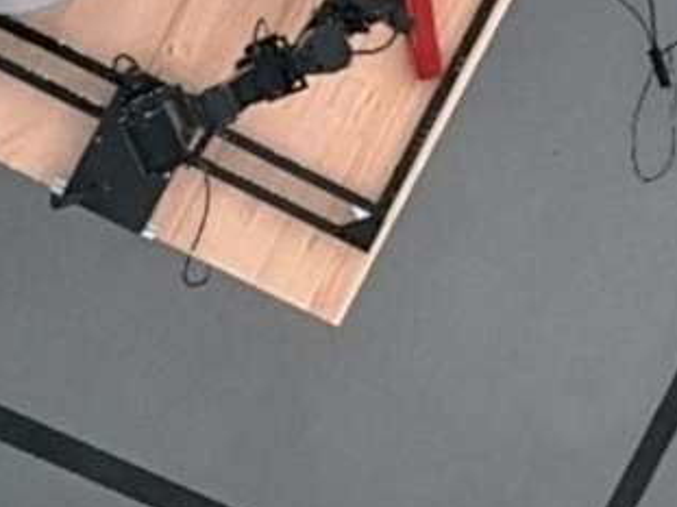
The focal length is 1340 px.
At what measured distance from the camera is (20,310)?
2.808 metres

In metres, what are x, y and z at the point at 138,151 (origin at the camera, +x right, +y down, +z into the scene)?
(-0.227, -0.117, 1.530)

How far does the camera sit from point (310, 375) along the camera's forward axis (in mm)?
2934

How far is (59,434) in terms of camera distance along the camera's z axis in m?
2.863

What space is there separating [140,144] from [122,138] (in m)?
0.407

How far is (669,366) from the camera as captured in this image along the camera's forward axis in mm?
3074

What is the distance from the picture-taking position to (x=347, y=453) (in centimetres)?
297.6

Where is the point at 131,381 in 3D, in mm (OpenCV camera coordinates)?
(-433, 268, 2871)

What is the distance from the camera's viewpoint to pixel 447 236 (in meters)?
2.935

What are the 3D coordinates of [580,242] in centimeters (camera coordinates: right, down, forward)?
(54.1, -2.4, 298.9)

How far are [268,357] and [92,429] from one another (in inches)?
15.56

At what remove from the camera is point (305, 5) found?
195.8cm

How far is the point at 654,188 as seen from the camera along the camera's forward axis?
299.8 cm

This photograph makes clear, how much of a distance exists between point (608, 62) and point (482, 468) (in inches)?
37.46

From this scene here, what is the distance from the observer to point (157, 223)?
197.4 centimetres
